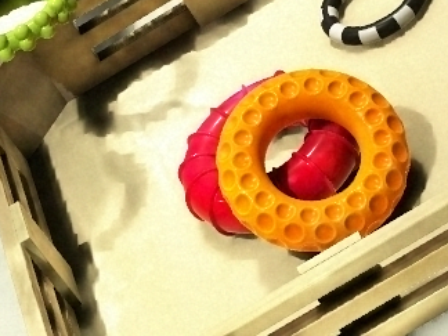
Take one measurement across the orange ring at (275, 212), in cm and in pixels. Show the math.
Actual size ≈ 8.9 cm
Edges: (221, 191), (403, 126)
Apparent size = √((403 - 221)² + (191 - 126)²) = 193 px
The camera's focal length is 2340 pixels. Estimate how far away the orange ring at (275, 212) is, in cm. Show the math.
Depth = focal length · actual size / apparent size = 2340 · 8.9 / 193 = 107.9 cm
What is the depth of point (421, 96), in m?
1.123
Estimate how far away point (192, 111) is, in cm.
120.2
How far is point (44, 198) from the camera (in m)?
1.210
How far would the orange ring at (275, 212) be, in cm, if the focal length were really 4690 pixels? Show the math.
Depth = focal length · actual size / apparent size = 4690 · 8.9 / 193 = 216.3 cm
